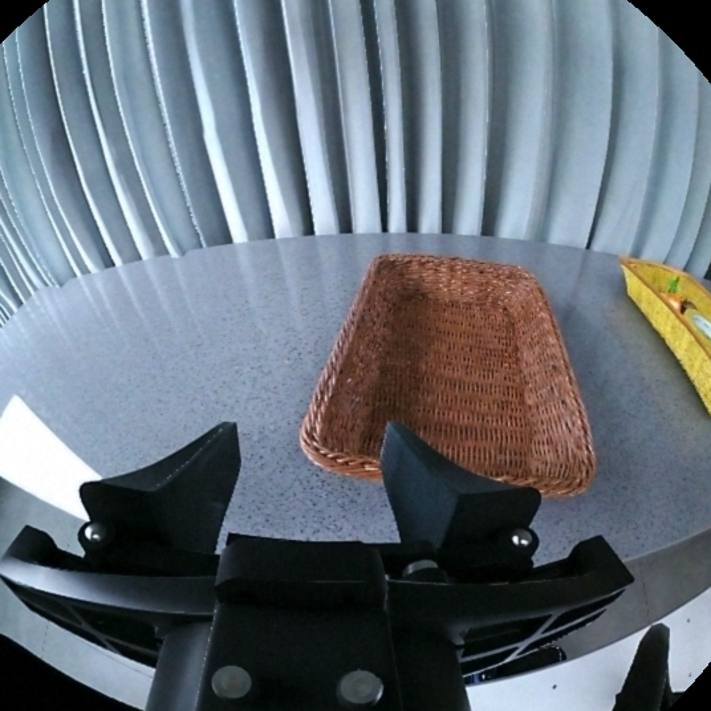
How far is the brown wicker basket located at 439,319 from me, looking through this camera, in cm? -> Roughly 41.9 cm.
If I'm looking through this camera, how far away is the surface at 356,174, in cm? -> I'd estimate 59.1 cm.
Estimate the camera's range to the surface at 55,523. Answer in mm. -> That's 920 mm.
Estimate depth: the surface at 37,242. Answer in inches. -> Roughly 24.5 in from the viewpoint.
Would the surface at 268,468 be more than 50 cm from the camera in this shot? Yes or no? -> No
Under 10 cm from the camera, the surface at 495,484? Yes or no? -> Yes
